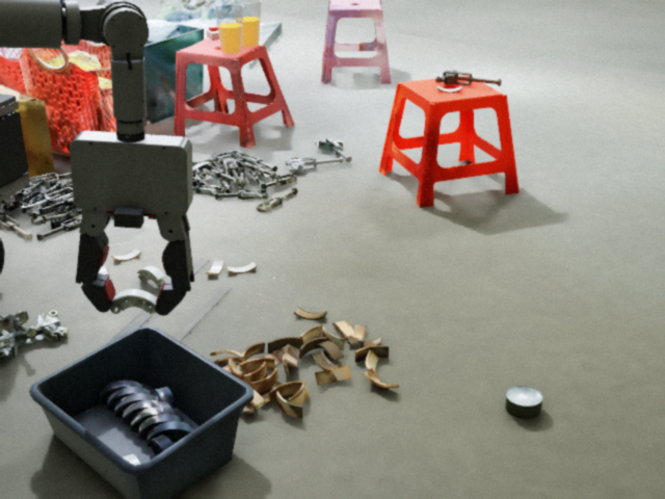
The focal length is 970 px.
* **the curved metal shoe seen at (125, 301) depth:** 1.6 m
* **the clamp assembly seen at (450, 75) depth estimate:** 2.4 m
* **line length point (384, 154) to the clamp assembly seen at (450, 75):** 0.3 m
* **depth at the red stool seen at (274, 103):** 2.9 m
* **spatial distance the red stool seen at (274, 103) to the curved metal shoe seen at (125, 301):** 1.4 m
